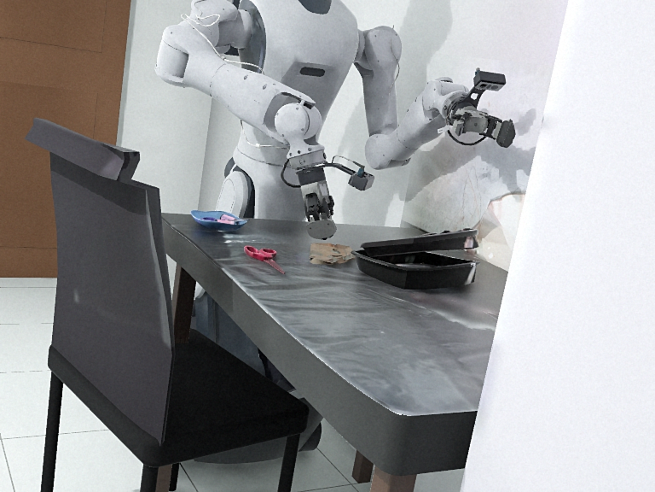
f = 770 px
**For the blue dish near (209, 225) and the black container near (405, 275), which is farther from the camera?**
the blue dish

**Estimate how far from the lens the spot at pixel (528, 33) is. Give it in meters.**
1.88 m

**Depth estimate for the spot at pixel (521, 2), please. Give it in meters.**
1.91 m

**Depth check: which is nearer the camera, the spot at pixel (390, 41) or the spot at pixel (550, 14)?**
the spot at pixel (550, 14)

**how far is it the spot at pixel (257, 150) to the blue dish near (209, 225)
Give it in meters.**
0.37 m

